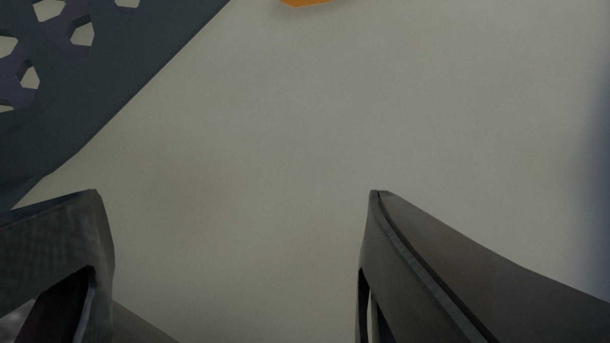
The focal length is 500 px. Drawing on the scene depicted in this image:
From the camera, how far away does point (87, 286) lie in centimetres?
7.3

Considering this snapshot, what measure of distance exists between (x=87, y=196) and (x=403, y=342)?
50mm

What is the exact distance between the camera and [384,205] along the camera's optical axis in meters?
0.066

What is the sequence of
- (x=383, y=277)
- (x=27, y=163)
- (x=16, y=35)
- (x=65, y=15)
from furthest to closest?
(x=65, y=15) → (x=27, y=163) → (x=16, y=35) → (x=383, y=277)

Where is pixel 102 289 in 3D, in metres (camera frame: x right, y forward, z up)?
(-0.029, 0.072, -0.017)

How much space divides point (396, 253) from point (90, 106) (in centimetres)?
10.3

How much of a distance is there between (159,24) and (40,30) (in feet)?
0.125

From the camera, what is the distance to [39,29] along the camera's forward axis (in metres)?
0.099

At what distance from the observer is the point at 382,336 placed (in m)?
0.065

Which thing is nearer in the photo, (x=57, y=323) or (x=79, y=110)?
(x=57, y=323)

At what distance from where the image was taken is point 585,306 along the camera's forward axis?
1.29 inches

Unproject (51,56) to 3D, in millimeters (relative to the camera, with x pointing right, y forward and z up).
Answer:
(-52, 105, 24)

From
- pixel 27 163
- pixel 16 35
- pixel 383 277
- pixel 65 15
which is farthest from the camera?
pixel 65 15

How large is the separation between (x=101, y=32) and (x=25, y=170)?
3.7 cm

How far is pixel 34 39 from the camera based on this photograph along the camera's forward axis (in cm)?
9.9

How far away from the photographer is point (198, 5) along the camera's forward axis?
14.6cm

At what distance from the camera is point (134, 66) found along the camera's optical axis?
0.133 m

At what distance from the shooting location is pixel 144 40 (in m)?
0.131

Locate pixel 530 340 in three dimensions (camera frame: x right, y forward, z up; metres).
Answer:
(0.013, 0.028, -0.009)

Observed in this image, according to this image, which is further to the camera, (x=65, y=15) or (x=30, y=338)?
(x=65, y=15)

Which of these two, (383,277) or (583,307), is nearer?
(583,307)
